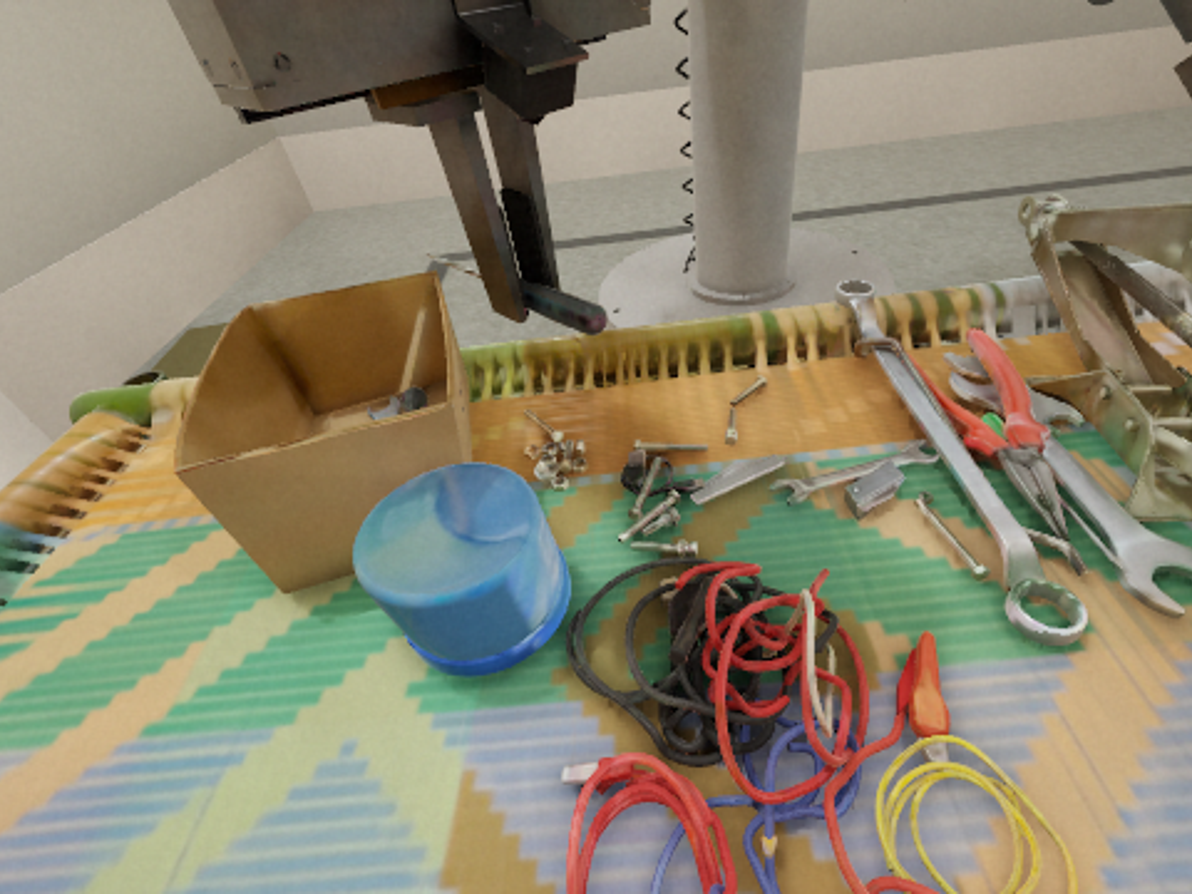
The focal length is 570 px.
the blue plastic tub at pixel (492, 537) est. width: 9.0 cm
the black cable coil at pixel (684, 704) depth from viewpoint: 24.9 cm
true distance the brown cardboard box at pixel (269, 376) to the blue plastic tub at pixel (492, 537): 27.0 cm
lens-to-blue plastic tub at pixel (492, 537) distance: 27.6 cm
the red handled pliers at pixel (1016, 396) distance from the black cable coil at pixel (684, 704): 32.1 cm
